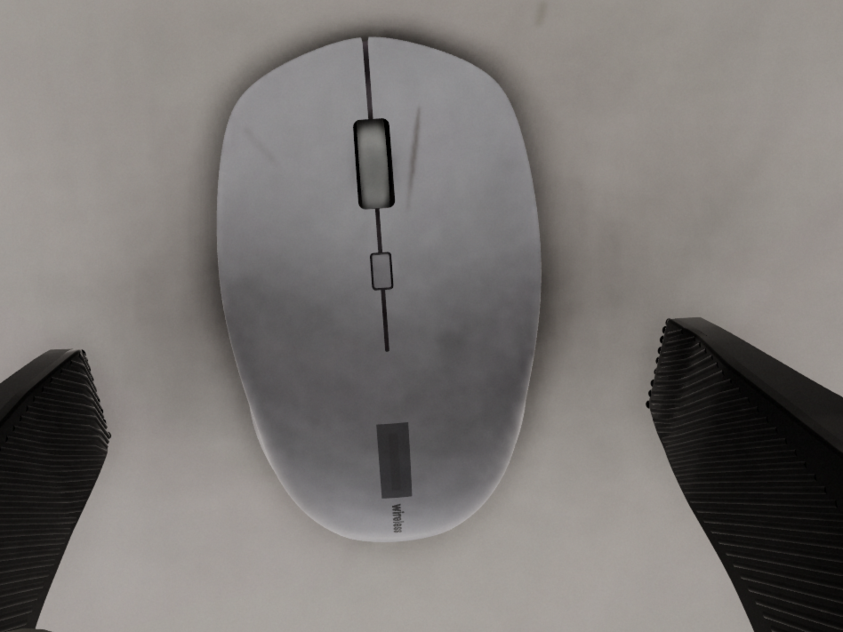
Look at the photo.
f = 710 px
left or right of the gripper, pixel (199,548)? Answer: left
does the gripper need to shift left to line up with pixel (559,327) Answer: No
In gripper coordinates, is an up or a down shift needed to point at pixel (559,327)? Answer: down
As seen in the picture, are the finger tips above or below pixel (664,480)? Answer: Above
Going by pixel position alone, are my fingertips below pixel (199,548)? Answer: No
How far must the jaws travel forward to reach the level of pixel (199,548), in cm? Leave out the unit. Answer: 1.6
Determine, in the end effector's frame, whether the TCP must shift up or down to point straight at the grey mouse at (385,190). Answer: up
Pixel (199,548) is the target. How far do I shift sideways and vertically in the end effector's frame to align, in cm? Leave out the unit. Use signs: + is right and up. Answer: -4.3, -6.2
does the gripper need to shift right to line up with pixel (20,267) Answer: No
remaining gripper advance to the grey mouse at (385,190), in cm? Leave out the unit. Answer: 1.4
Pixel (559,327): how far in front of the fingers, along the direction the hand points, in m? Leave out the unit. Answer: 0.029
